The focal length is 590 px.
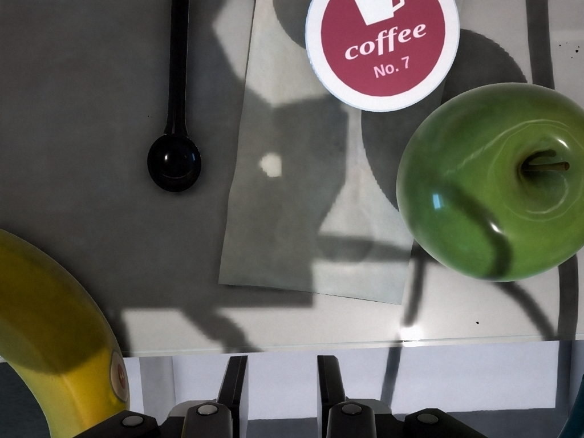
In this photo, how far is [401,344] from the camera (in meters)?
0.262

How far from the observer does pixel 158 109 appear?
242 mm

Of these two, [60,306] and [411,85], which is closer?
[411,85]

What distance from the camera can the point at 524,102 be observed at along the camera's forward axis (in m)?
0.185

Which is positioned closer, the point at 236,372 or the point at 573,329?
the point at 236,372

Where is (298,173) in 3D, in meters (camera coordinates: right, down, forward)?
(0.003, -0.019, 0.246)

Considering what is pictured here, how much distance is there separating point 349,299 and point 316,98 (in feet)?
0.286

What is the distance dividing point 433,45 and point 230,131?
3.54 inches

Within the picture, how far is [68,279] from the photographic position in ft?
0.791

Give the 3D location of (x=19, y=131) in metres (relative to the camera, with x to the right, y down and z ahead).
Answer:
(-0.112, -0.036, 0.242)

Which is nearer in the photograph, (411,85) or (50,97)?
(411,85)

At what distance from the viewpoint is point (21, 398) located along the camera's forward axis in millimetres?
1186

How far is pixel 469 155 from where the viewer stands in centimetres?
18.3

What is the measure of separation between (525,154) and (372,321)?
4.09 inches

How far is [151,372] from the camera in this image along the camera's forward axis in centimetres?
37.2

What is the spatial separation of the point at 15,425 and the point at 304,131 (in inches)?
47.13

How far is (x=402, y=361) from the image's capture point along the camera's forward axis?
444 millimetres
